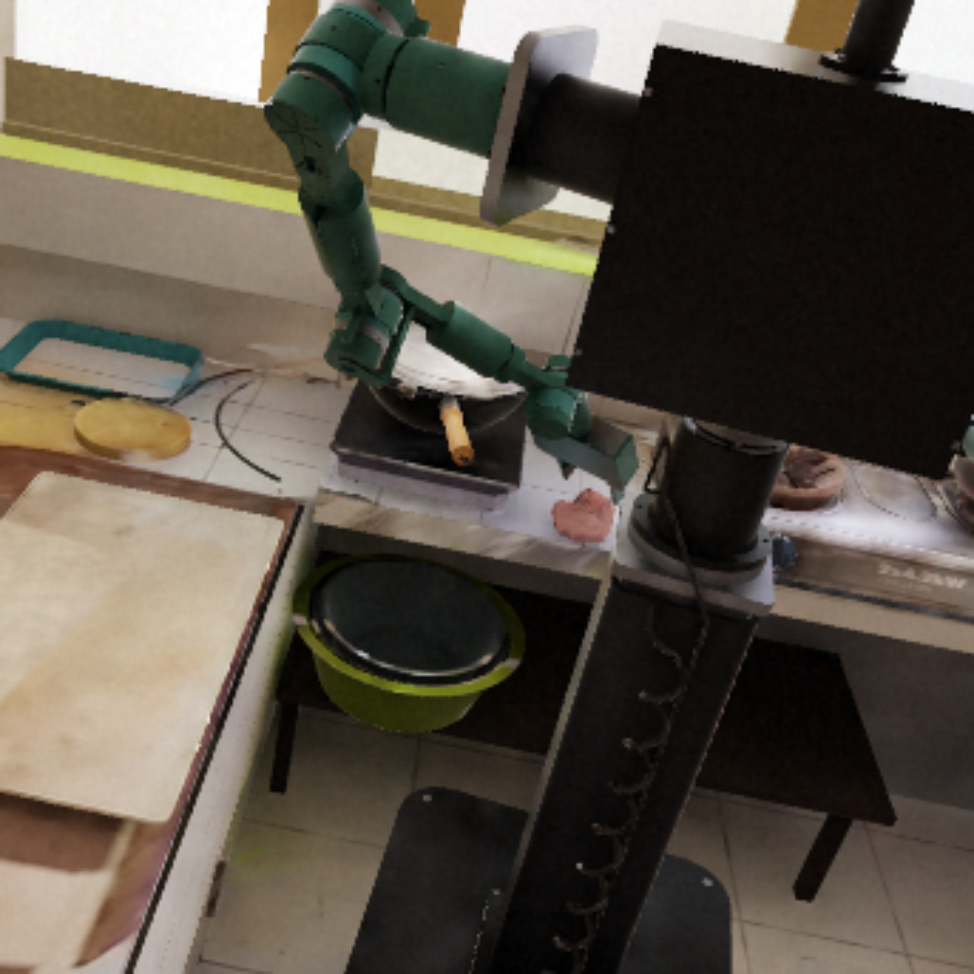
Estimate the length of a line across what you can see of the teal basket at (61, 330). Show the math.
Real size ≈ 31.7 cm
Opposite edges: (6, 344), (192, 381)
Size in the image = √((192 − 6)² + (381 − 344)²) = 190 px
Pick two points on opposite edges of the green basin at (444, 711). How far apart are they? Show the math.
Real size ≈ 36.1 cm
Opposite edges: (306, 643), (525, 643)
Size in the image = 525 − 306 = 219 px
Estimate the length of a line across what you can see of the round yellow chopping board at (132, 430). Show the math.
Real size ≈ 17.9 cm
Opposite edges: (73, 430), (192, 430)
Size in the image = 192 − 73 = 119 px
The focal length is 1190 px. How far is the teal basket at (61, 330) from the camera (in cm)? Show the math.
Distance from the camera = focal length × real size / size in the image = 1190 × 31.7 / 190 = 198.5 cm
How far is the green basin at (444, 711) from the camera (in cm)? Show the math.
Distance from the camera = focal length × real size / size in the image = 1190 × 36.1 / 219 = 196.2 cm
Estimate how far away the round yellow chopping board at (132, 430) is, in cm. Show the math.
Distance from the camera = focal length × real size / size in the image = 1190 × 17.9 / 119 = 179.0 cm
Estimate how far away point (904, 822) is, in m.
2.389
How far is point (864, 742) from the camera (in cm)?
207.0
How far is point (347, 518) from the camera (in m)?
1.752
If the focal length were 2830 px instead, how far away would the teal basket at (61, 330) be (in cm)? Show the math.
Distance from the camera = focal length × real size / size in the image = 2830 × 31.7 / 190 = 472.2 cm
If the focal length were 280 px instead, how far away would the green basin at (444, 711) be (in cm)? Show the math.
Distance from the camera = focal length × real size / size in the image = 280 × 36.1 / 219 = 46.2 cm
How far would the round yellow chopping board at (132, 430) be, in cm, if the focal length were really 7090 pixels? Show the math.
Distance from the camera = focal length × real size / size in the image = 7090 × 17.9 / 119 = 1066.5 cm
